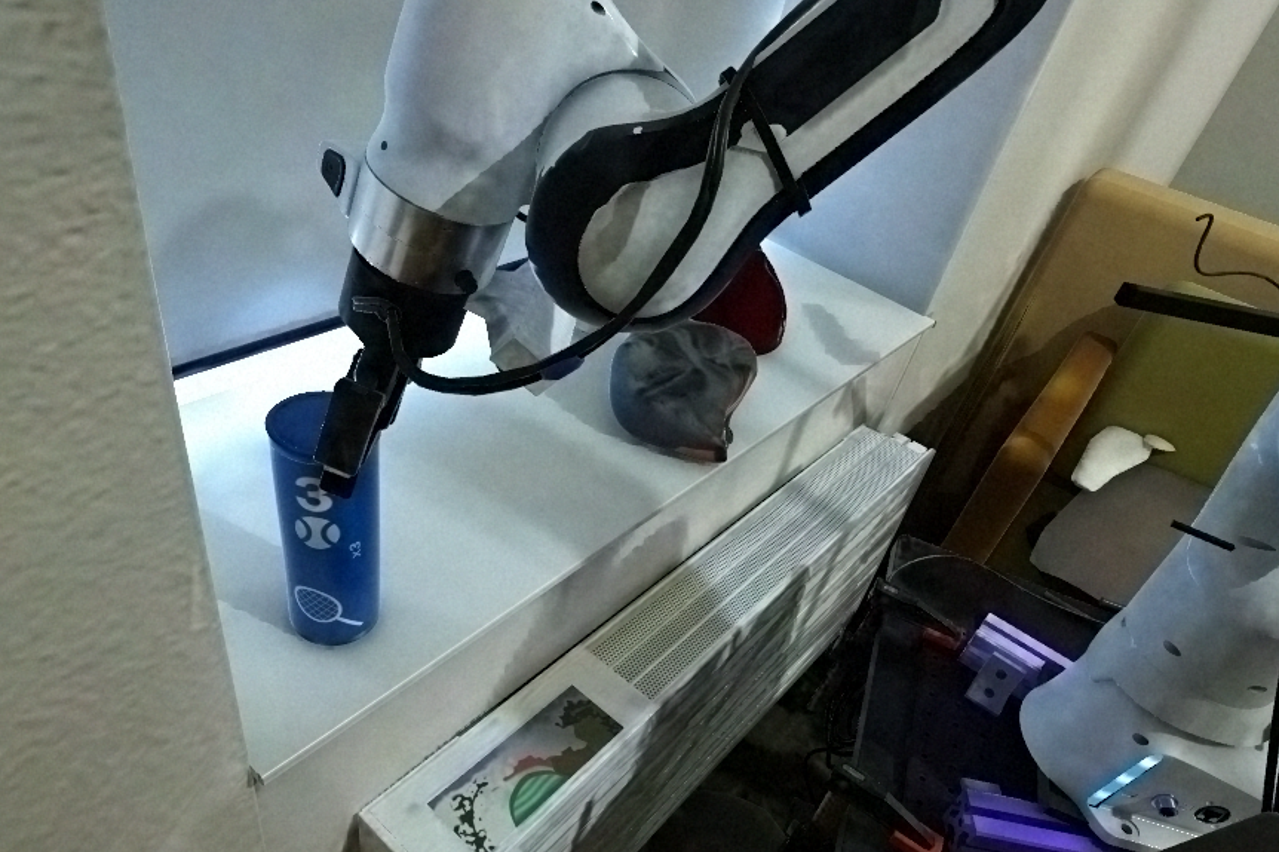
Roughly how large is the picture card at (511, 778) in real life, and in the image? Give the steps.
Physical span: about 19.9 cm
Opposite edges: (454, 832), (593, 703)
Apparent span = sqrt((593 - 454)^2 + (832 - 703)^2) = 190 px
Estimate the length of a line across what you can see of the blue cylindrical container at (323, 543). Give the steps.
Physical span: about 7.2 cm
Opposite edges: (282, 545), (379, 541)
Apparent span = sqrt((379 - 282)^2 + (545 - 541)^2) = 97 px
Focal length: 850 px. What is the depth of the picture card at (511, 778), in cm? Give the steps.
Depth = focal length * physical span / apparent span = 850 * 19.9 / 190 = 89.0 cm
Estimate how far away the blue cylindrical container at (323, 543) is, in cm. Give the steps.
Depth = focal length * physical span / apparent span = 850 * 7.2 / 97 = 63.1 cm
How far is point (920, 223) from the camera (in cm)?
135.7
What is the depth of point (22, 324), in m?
0.34
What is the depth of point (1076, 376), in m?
1.55
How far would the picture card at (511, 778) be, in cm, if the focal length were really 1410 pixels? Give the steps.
Depth = focal length * physical span / apparent span = 1410 * 19.9 / 190 = 147.7 cm
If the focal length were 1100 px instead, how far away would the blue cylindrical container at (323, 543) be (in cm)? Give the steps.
Depth = focal length * physical span / apparent span = 1100 * 7.2 / 97 = 81.6 cm
